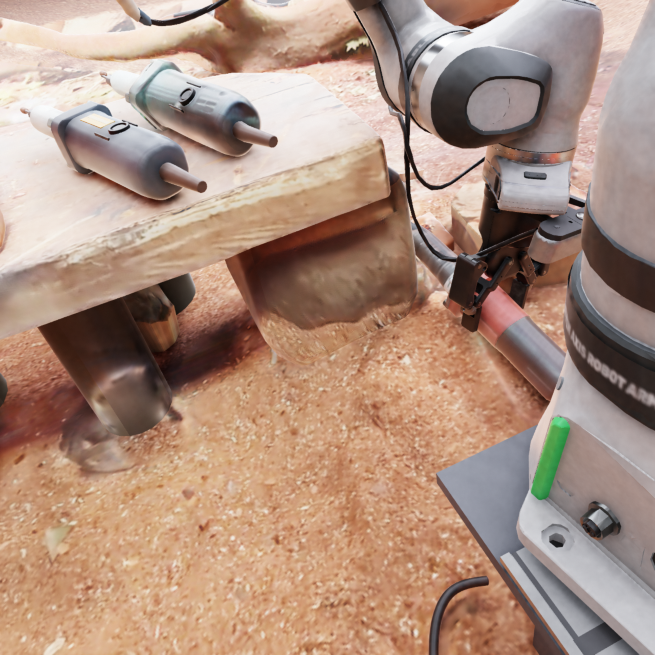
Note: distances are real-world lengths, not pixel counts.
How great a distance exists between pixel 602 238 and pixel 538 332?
48.3cm

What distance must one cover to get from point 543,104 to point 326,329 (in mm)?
352

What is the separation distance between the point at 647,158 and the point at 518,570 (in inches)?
9.22

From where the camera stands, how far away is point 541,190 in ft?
1.83

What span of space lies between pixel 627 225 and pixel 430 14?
460 millimetres

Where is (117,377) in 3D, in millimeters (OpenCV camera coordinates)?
(-256, 61, 716)

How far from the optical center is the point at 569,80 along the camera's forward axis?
0.53 metres

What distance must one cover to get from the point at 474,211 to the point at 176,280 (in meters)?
0.46

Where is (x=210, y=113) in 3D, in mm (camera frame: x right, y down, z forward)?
(-117, -214, 588)

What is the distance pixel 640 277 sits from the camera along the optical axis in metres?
0.22

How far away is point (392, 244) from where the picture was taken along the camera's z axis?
2.302 feet

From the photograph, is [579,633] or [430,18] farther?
[430,18]

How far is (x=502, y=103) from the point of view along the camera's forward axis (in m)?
0.52

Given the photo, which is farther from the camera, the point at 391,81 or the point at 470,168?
the point at 470,168

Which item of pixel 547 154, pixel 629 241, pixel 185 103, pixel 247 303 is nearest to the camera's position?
pixel 629 241

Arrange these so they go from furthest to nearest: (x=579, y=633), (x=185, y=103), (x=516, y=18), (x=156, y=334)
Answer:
(x=156, y=334)
(x=185, y=103)
(x=516, y=18)
(x=579, y=633)

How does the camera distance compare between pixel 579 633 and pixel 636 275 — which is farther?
pixel 579 633

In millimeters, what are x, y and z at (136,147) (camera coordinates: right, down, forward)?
(-176, -165, 541)

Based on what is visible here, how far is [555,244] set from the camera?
56.2 centimetres

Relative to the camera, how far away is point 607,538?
297 mm

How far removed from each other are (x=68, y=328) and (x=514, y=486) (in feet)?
1.65

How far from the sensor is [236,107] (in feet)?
1.92

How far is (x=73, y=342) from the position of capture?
66.8 cm
